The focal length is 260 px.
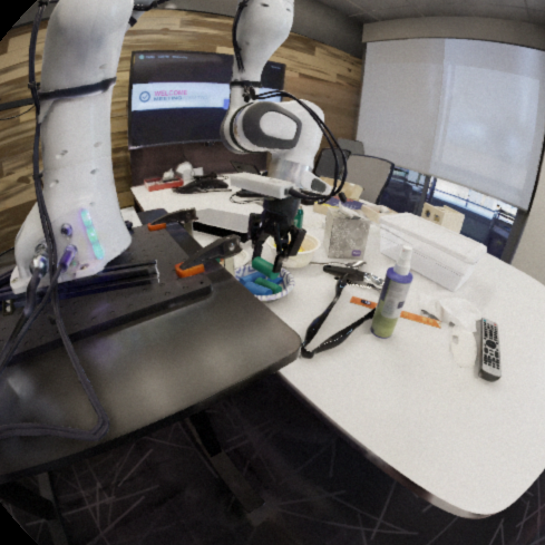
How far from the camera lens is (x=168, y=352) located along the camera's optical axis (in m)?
0.250

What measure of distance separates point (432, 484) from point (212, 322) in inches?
14.18

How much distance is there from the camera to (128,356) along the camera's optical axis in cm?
23.9

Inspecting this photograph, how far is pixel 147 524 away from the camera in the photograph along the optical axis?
57.0 centimetres

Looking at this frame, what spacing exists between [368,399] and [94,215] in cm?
47.6

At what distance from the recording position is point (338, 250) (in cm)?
75.7

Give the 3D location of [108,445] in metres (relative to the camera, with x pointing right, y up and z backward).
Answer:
(-0.143, -0.143, -0.157)

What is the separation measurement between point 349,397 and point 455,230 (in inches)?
37.01

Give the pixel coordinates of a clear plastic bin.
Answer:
(453, 271)

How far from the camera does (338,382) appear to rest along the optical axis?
38.7cm

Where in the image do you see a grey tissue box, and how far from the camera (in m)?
(339, 244), 0.748 m

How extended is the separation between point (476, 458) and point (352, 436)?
0.203 m

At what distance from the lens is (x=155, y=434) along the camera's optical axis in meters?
0.933

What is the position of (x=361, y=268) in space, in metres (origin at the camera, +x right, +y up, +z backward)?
(0.257, 0.013, -0.726)

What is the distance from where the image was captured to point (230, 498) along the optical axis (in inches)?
28.29

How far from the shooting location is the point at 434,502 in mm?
204

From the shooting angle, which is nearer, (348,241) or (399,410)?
(399,410)

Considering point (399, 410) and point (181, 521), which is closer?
point (399, 410)

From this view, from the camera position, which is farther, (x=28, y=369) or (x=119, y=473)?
(x=119, y=473)
